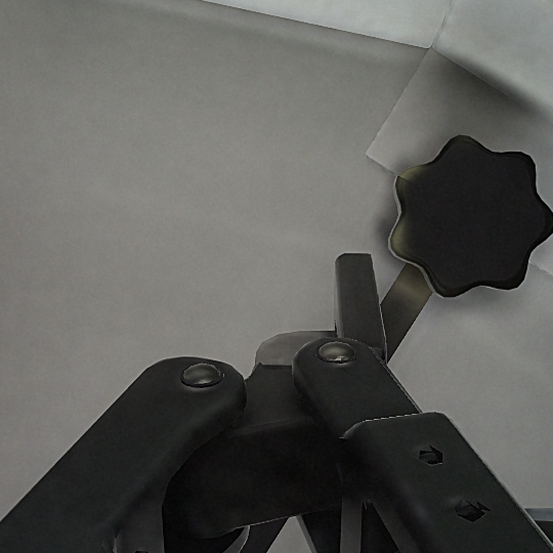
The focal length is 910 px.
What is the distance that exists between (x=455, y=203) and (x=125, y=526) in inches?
4.35

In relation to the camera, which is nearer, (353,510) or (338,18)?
(353,510)

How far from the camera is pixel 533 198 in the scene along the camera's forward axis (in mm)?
182

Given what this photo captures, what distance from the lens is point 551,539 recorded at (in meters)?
0.091

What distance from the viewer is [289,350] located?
135mm

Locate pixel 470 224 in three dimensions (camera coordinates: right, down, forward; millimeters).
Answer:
(38, -10, 183)

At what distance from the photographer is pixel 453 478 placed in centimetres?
9.0

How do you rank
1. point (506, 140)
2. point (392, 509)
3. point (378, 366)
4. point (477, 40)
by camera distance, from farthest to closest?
1. point (506, 140)
2. point (477, 40)
3. point (378, 366)
4. point (392, 509)

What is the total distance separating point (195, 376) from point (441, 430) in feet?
0.110

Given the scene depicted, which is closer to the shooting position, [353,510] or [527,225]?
[353,510]

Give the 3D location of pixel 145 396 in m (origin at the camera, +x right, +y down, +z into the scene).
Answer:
(-0.016, 0.015, 0.113)

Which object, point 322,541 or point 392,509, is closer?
point 392,509

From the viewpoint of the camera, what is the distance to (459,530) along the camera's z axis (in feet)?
0.272

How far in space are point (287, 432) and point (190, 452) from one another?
0.050 ft

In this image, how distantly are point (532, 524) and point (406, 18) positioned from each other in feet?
0.399

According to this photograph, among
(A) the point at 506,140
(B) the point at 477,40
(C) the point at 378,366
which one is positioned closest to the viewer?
(C) the point at 378,366

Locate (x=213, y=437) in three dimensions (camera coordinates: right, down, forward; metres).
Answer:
(-0.008, 0.020, 0.115)

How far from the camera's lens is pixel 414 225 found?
18.3 centimetres

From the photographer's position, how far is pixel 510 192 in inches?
7.18

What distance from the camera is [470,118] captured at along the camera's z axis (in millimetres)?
197

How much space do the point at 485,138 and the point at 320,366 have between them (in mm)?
96

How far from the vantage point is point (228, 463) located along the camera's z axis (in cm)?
11.7
